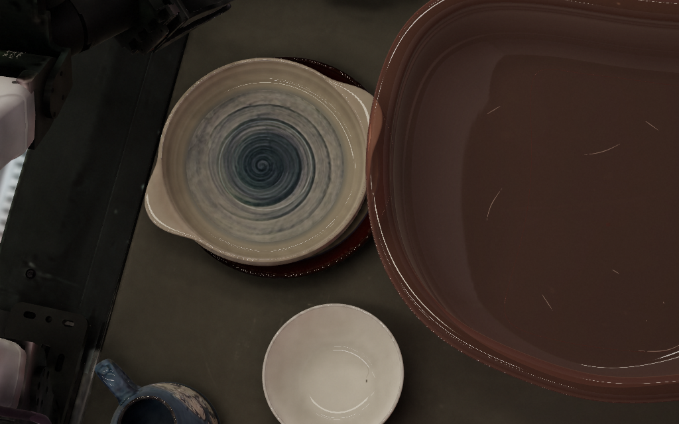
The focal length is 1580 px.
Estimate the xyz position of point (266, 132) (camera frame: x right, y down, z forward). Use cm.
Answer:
(-6.5, -7.1, 141.3)

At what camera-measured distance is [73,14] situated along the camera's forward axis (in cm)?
122.9

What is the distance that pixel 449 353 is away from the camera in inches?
54.13

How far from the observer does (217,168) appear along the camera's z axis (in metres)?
1.404

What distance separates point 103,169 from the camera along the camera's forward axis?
1.433 meters

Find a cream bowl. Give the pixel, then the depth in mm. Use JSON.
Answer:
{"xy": [311, 356], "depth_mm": 1372}

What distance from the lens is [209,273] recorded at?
140.7cm

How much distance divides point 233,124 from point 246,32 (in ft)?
0.328

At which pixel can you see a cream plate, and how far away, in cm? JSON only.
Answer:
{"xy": [255, 183], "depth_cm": 140.2}

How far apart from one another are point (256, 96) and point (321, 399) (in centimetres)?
27.8

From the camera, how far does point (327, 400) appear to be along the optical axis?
1363mm

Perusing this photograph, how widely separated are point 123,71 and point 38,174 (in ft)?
0.403

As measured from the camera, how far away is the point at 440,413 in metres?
1.363

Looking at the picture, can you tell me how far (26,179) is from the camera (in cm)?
143.2

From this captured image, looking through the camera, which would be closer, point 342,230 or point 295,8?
point 342,230

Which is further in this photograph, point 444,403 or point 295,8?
point 295,8

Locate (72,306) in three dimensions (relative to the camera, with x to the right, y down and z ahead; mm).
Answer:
(-237, 84, 1404)

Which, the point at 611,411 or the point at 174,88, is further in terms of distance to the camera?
the point at 174,88

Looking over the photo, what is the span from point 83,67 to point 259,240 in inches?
9.40
